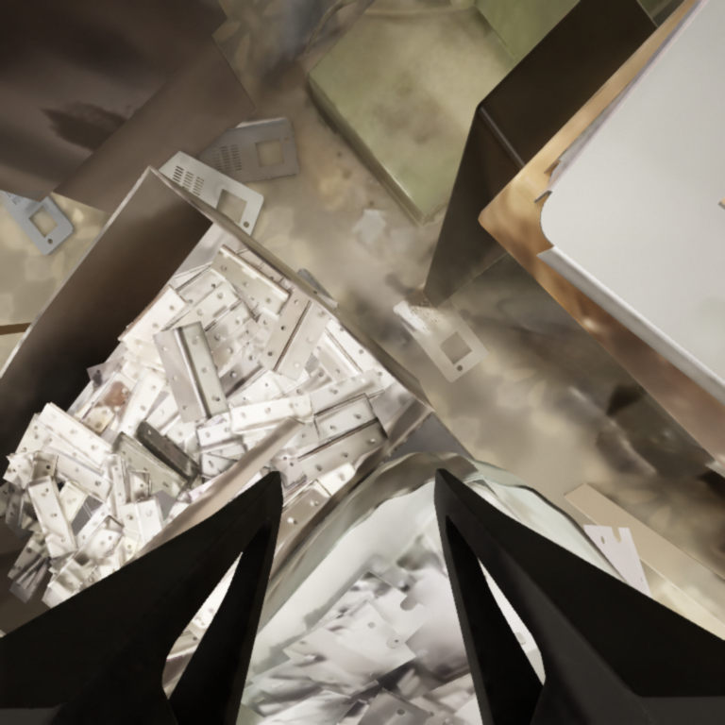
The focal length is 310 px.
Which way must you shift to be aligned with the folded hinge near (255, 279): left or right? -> left
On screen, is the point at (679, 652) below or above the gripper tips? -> below
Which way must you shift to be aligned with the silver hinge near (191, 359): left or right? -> left
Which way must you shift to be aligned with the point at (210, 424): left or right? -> left
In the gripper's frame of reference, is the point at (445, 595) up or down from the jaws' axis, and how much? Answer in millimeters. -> 205 down
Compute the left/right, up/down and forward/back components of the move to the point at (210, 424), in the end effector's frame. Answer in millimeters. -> 140 left, then 78 down, then 166 forward
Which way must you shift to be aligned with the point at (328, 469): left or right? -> left
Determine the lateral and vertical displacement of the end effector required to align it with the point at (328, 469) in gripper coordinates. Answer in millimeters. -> 25 left, then 88 down
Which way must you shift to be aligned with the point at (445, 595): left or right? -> right
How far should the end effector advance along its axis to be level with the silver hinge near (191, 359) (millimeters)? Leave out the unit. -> 134
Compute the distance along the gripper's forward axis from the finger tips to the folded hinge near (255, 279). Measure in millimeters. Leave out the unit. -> 176
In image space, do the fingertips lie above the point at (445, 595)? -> yes
